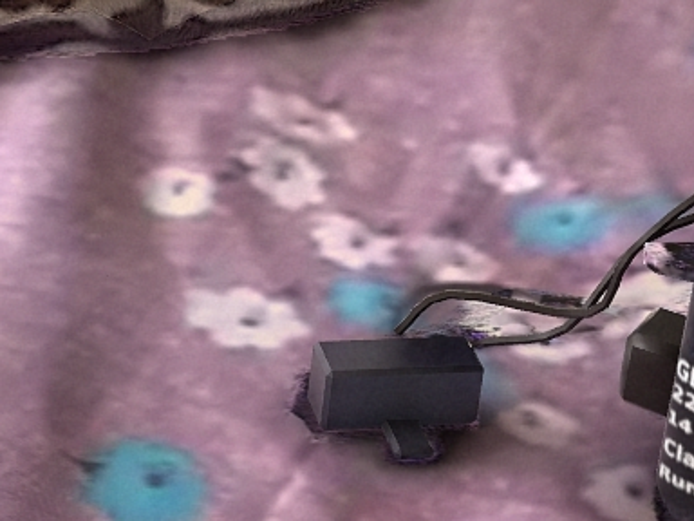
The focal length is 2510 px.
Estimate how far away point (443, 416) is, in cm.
49.4
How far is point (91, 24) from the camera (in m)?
0.627
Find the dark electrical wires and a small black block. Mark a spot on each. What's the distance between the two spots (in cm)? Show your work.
Dark electrical wires: at (579, 313), depth ≈ 48.7 cm
Small black block: at (431, 378), depth ≈ 48.9 cm
Gap across the image ≈ 3.1 cm
Depth gap = 48.9 − 48.7 = 0.2 cm
Distance = √(gap across the image² + depth gap²) = √(3.1² + 0.2²) = 3.1 cm
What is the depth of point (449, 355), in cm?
49.3
